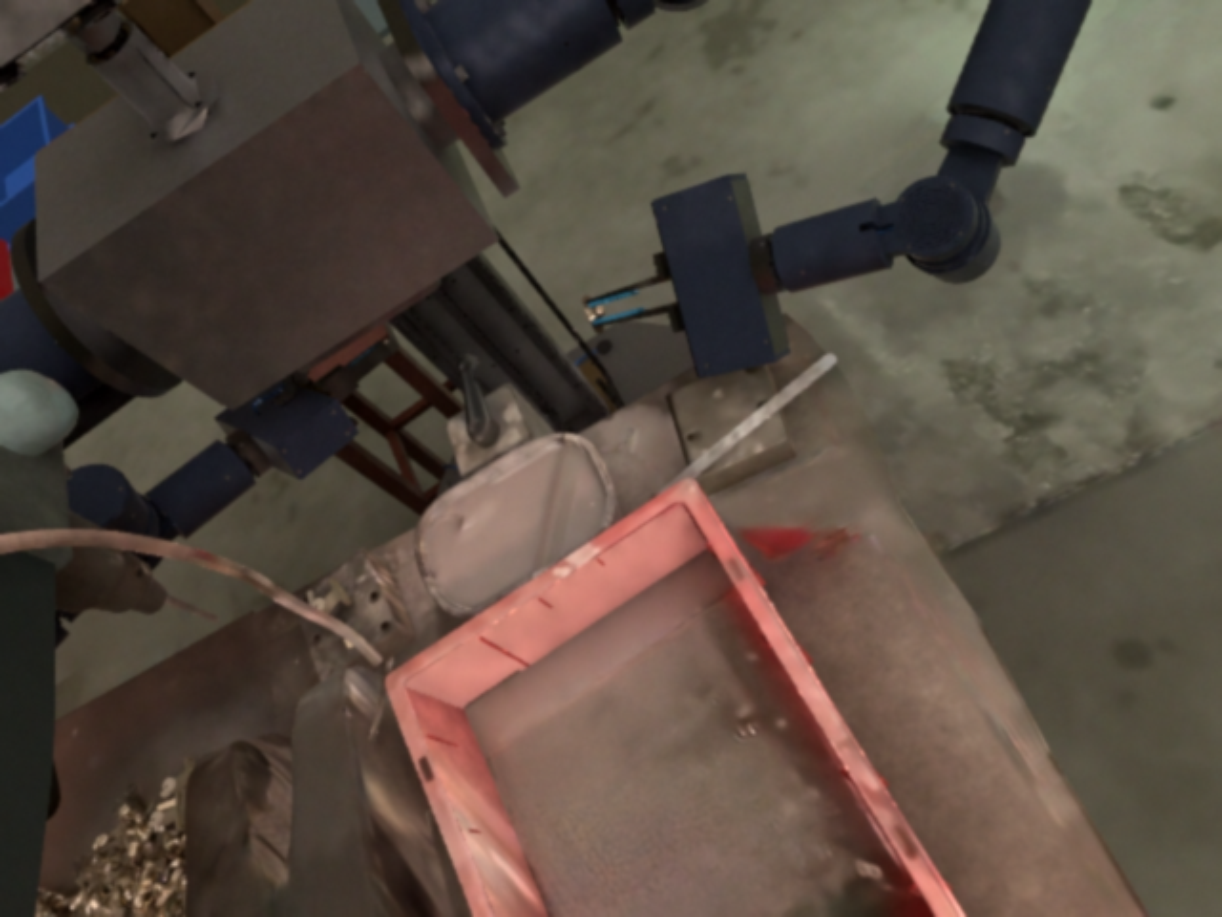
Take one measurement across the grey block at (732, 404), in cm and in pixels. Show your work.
Physical size ≈ 9.9 cm
Opposite edges: (676, 430), (775, 386)
Size in pixels = √((775 - 676)² + (430 - 386)²) = 108 px
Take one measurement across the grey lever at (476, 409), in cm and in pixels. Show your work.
Physical size ≈ 9.8 cm
Opposite edges: (458, 359), (489, 446)
Size in pixels = √((489 - 458)² + (446 - 359)²) = 92 px
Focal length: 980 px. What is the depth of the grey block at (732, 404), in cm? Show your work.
Distance from the camera = focal length × physical size / size in pixels = 980 × 9.9 / 108 = 89.8 cm
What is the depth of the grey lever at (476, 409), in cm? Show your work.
Distance from the camera = focal length × physical size / size in pixels = 980 × 9.8 / 92 = 104.4 cm
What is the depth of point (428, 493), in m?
1.88
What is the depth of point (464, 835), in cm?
73.6
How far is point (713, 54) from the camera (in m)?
2.44
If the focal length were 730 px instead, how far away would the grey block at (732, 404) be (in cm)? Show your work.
Distance from the camera = focal length × physical size / size in pixels = 730 × 9.9 / 108 = 66.9 cm
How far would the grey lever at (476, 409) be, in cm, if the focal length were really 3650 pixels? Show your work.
Distance from the camera = focal length × physical size / size in pixels = 3650 × 9.8 / 92 = 388.8 cm
